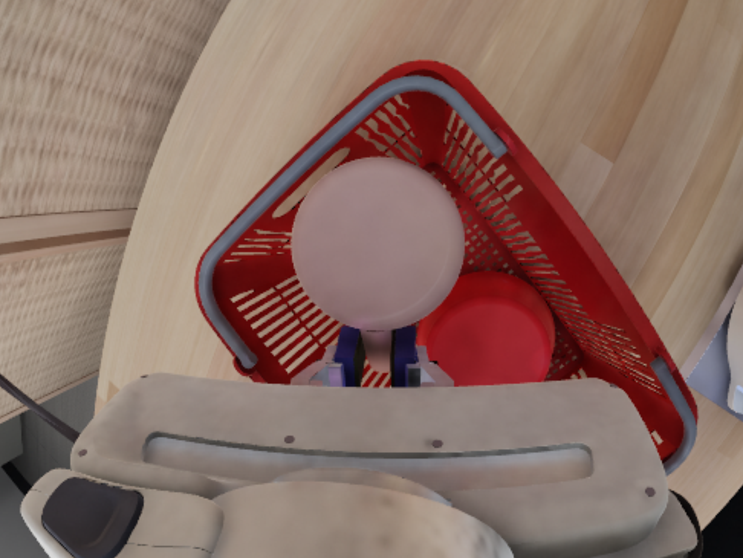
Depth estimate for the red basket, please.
20.1 cm
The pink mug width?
7.6 cm
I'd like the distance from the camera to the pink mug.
18.0 cm
